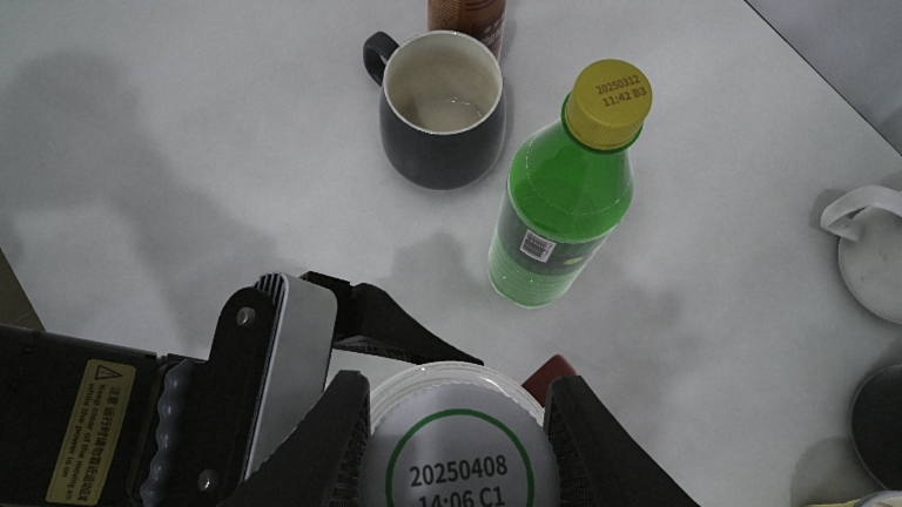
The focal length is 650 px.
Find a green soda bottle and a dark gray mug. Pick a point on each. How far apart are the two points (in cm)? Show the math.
Green soda bottle: pixel (546, 220), depth ≈ 30.3 cm
Dark gray mug: pixel (436, 68), depth ≈ 47.9 cm
Gap in the image plane ≈ 13.3 cm
Depth gap = 47.9 − 30.3 = 17.6 cm
Straight-line distance = √(gap in the image plane² + depth gap²) = √(13.3² + 17.6²) = 22.1 cm
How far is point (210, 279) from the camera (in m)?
0.469
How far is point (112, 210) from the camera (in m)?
0.483
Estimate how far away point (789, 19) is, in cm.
52.7
